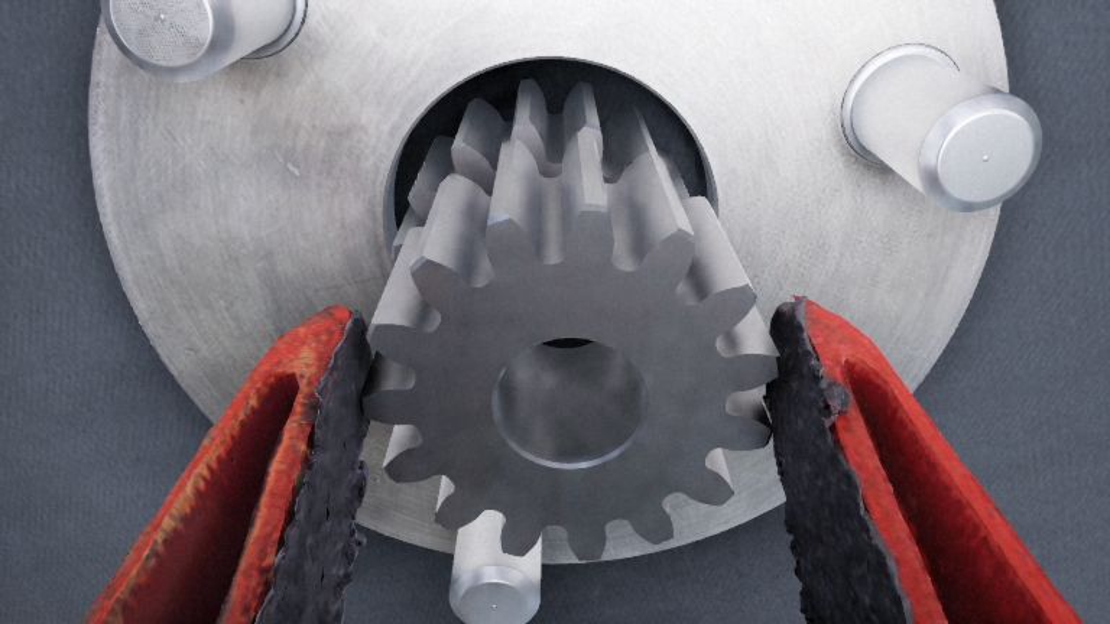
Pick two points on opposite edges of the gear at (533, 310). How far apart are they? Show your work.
Actual span: about 4.7 cm
Edge pixels: (465, 177), (653, 544)
Span in the image = sqrt((653 - 465)^2 + (544 - 177)^2) = 412 px
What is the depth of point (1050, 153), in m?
0.13
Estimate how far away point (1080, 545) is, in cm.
16.8
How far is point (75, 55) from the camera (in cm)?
12.3
